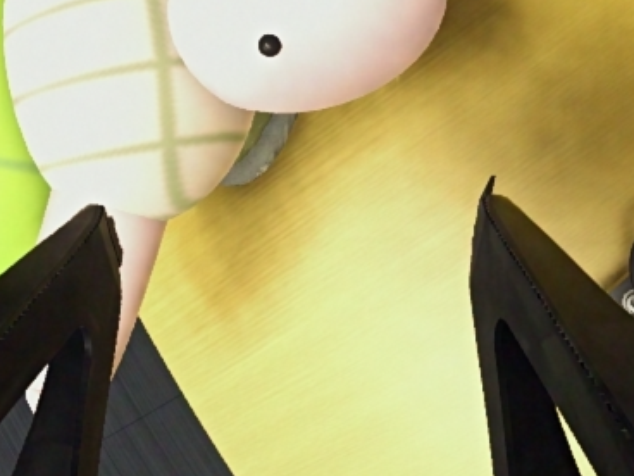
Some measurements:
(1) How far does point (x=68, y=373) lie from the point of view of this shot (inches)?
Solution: about 3.5 in
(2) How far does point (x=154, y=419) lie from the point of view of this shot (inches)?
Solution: about 53.6 in
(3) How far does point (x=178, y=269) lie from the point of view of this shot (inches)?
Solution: about 16.1 in
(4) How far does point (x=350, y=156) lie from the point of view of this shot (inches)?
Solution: about 14.2 in
